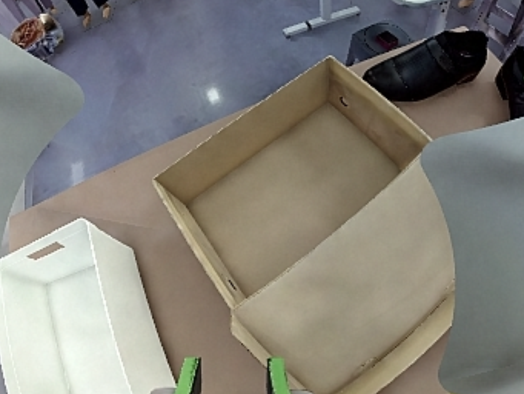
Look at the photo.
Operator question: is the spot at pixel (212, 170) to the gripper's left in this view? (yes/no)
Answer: yes
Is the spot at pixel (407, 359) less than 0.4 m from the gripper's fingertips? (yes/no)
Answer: yes
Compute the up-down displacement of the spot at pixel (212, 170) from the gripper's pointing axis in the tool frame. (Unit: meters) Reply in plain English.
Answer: Just 0.122 m up.
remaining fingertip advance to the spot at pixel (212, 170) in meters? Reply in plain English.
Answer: About 0.347 m, forward only.
